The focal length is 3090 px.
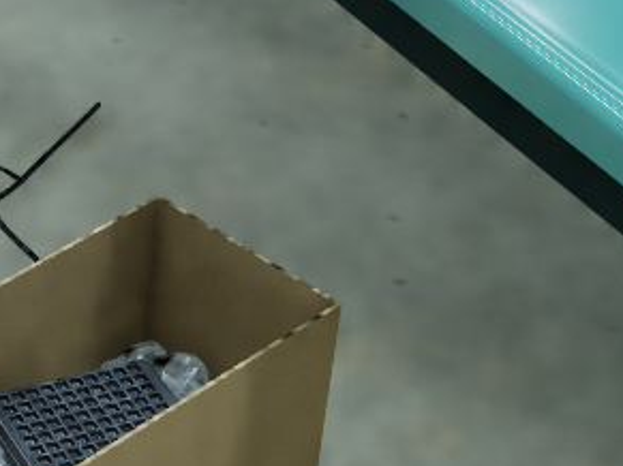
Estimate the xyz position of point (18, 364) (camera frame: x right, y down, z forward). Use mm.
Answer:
(-257, 116, 2704)

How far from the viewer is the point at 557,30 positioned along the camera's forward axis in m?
2.29

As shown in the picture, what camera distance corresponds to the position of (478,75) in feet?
7.72

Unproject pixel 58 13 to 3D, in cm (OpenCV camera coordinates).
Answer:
(-29.8, -25.9, 363.8)

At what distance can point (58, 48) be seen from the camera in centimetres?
357.7

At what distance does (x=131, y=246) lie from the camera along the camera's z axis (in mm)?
2761

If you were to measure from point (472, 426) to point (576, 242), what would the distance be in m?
0.36

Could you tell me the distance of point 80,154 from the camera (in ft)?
11.17

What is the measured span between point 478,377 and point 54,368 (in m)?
0.57

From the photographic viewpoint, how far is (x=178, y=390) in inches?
108.54

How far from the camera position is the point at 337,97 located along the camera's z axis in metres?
3.56

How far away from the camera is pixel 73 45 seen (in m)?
3.58

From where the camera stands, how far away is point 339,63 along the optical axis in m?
3.62

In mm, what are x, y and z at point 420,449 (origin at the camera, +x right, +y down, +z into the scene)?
(108, 215, 3051)

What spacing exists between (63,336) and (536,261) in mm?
756
